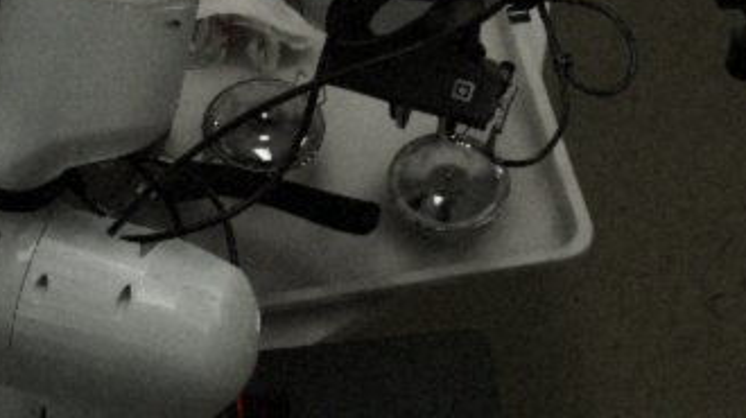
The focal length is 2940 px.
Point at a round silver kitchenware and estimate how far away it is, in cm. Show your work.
Pixel: (462, 197)
Opposite edges: (386, 183), (510, 183)
Size in the image = 510 − 386 = 124 px
True size ≈ 10.0 cm
Distance = focal length × true size ÷ size in the image = 2940 × 10.0 ÷ 124 = 237.1 cm
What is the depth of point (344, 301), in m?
2.328
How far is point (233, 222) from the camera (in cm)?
237.0
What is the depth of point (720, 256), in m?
3.245
